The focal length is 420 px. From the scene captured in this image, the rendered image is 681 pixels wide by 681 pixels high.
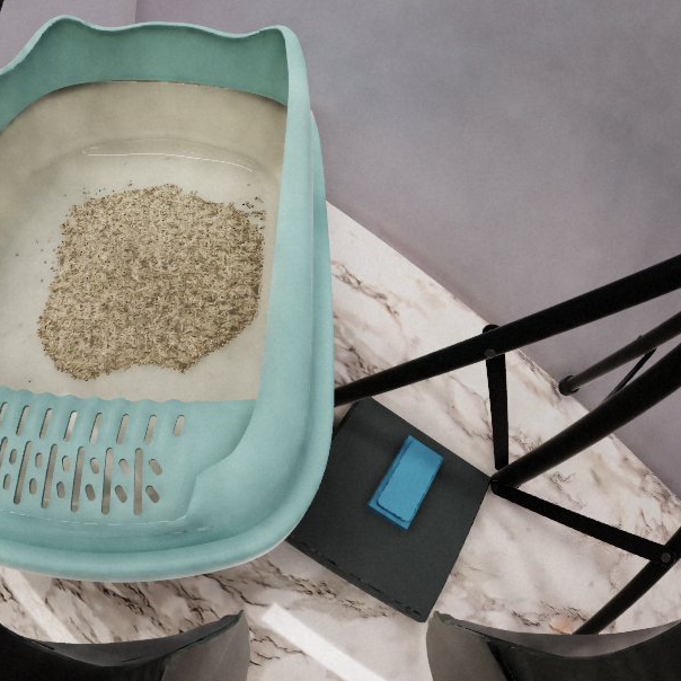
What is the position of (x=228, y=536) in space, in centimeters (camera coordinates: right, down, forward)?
(-4.8, 8.4, 16.5)

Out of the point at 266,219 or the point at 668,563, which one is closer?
the point at 668,563

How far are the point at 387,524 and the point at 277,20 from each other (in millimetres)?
506

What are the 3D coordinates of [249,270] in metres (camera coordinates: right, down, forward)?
(-0.081, -0.063, 0.370)

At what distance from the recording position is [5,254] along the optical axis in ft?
1.026

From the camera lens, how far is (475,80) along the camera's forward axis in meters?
0.311

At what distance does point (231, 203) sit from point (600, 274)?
0.373 meters

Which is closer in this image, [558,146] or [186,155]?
[558,146]

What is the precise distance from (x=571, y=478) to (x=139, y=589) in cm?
37.0

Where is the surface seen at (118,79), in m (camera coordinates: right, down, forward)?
(-0.246, -0.292, 0.367)

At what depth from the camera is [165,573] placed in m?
0.150

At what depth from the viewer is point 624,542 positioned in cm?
18.5

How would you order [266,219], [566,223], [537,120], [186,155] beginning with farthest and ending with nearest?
[186,155] > [266,219] > [566,223] > [537,120]

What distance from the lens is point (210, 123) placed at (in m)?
0.431

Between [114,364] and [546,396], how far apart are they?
1.300 ft

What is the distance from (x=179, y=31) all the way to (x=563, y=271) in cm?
44.5

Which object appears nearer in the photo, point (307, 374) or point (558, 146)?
point (307, 374)

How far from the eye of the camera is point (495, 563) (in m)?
0.284

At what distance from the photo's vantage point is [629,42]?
0.211 metres

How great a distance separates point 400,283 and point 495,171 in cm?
14.7

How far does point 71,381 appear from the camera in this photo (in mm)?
273

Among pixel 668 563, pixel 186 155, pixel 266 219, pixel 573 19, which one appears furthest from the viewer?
pixel 186 155

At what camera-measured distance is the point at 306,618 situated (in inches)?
9.17
